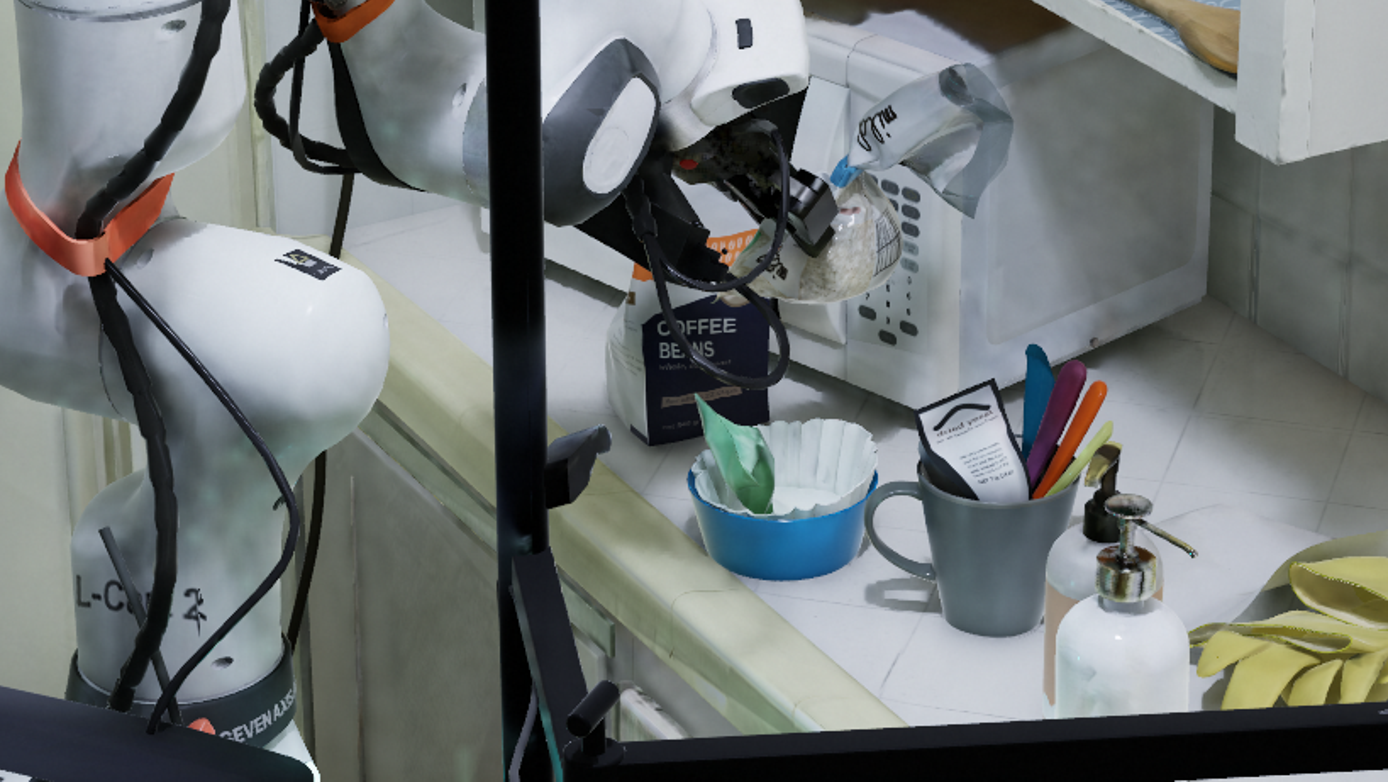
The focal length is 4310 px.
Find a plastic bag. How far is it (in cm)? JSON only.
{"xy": [970, 126], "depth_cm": 263.4}
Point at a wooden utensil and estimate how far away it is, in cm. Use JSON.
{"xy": [1221, 44], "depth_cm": 250.1}
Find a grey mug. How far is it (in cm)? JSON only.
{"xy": [1002, 601], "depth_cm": 260.4}
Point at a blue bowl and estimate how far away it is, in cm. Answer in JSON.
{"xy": [843, 535], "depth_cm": 268.7}
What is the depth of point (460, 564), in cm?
297.0
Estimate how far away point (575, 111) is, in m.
2.391
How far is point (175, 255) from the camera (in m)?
2.183
